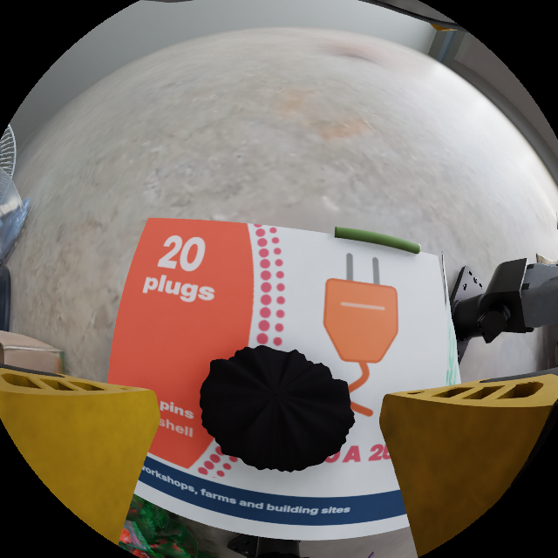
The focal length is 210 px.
Of pixel (x=317, y=159) and the black cloth seen at (x=257, y=426), which one is farther from the camera?
[A] pixel (x=317, y=159)
[B] the black cloth seen at (x=257, y=426)
A
Check which of pixel (x=105, y=132) and pixel (x=433, y=349) is farther from the camera.
[A] pixel (x=433, y=349)
[B] pixel (x=105, y=132)
B
Which is closer: pixel (x=320, y=117), pixel (x=345, y=197)?
[A] pixel (x=345, y=197)
[B] pixel (x=320, y=117)
A
depth of pixel (x=218, y=212)
[A] 327 mm
[B] 197 mm
A
What's the distance to pixel (x=191, y=196) from the camera position?
[A] 537 mm
[B] 852 mm
[C] 338 mm
C
What's the length of the vector from pixel (x=218, y=212) to the black cloth seen at (x=257, y=426)?
[A] 324 mm
[B] 691 mm
A
